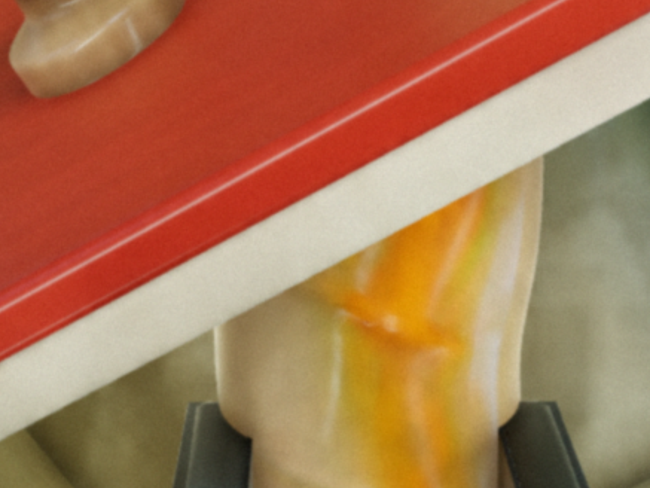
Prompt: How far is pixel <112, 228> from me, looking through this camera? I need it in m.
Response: ~0.108 m.

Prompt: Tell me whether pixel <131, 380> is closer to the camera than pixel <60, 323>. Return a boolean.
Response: False

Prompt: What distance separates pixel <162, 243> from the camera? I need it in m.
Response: ~0.107 m.

